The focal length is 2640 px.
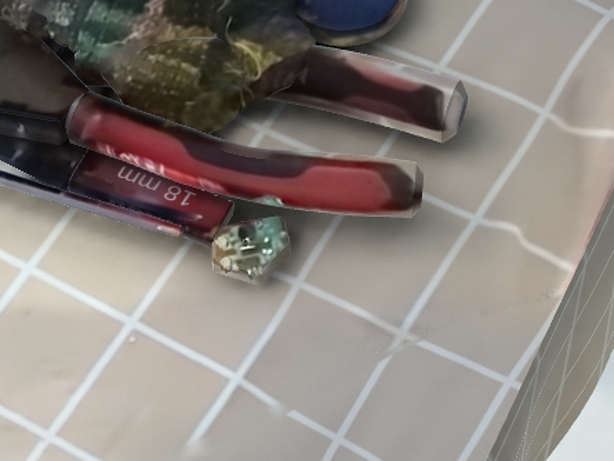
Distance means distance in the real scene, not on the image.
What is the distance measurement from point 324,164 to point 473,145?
0.228ft

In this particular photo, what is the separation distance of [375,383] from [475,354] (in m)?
0.037

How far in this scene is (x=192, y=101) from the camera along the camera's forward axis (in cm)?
96.7

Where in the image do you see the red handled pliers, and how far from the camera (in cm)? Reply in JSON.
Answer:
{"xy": [28, 86], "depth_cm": 96.1}

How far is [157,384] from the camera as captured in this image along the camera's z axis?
3.030ft

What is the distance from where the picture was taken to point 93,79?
0.972 meters

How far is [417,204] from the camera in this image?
0.938 meters

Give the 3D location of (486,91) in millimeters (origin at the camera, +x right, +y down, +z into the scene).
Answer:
(67, -52, 989)

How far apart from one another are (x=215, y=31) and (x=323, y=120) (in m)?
0.052

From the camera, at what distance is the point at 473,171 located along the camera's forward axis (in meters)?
0.971

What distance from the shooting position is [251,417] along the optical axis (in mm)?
917

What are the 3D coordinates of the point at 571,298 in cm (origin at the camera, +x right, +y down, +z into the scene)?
(9.6, 2.5, 96.1)

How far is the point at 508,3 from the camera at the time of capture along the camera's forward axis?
101.1cm

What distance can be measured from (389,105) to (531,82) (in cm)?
6.3

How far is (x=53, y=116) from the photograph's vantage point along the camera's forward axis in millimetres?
952
